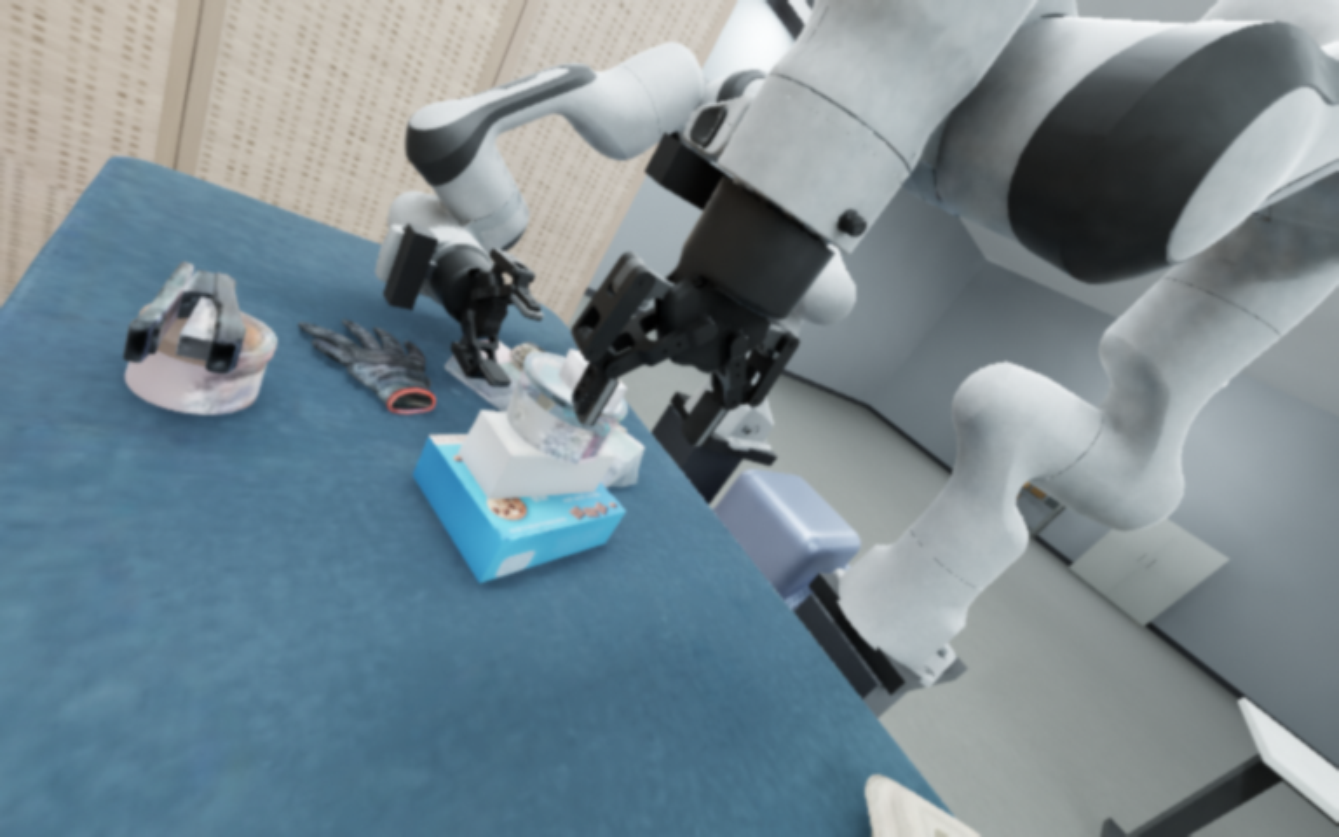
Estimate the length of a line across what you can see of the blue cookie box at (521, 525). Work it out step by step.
True size ≈ 17.4 cm
Opposite edges: (422, 490), (589, 549)
Size in pixels = √((589 - 422)² + (549 - 490)²) = 177 px
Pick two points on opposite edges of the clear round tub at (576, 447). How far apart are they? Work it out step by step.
True size ≈ 9.6 cm
Opposite edges: (510, 400), (602, 449)
Size in pixels = √((602 - 510)² + (449 - 400)²) = 104 px
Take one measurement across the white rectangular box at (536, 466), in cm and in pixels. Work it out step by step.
True size ≈ 14.2 cm
Opposite edges: (462, 444), (597, 485)
Size in pixels = √((597 - 462)² + (485 - 444)²) = 141 px
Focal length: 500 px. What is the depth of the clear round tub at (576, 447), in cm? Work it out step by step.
Depth = focal length × true size / size in pixels = 500 × 9.6 / 104 = 46.2 cm
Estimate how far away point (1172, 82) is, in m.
0.18
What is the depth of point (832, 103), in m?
0.22
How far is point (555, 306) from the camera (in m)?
1.69
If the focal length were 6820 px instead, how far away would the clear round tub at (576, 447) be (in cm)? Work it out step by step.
Depth = focal length × true size / size in pixels = 6820 × 9.6 / 104 = 629.5 cm
